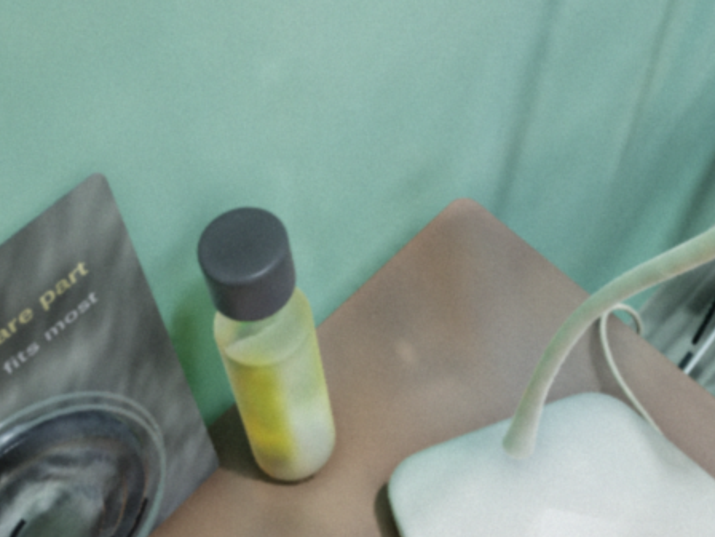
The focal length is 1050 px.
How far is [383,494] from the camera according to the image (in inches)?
17.18

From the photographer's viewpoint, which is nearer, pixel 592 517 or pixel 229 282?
pixel 229 282

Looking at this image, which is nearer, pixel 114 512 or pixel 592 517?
pixel 114 512

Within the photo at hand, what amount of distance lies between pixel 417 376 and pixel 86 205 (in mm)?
201

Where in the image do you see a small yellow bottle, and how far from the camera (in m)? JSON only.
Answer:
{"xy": [286, 414], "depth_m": 0.394}

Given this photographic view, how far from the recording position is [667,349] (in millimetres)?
1246

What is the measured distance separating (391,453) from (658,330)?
88.6cm

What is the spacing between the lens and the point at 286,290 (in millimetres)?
352

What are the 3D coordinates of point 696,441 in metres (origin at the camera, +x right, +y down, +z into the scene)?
(0.147, 0.075, 0.449)

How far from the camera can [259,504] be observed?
17.10 inches

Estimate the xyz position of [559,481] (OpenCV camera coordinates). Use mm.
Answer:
(79, 84, 405)

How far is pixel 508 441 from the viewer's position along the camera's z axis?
403 millimetres

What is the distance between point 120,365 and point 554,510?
0.566ft

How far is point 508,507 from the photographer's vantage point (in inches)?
15.69

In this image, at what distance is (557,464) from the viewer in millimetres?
410

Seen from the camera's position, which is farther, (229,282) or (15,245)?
(229,282)

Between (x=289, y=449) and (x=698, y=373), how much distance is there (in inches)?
36.33

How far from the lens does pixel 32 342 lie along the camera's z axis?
1.049 ft
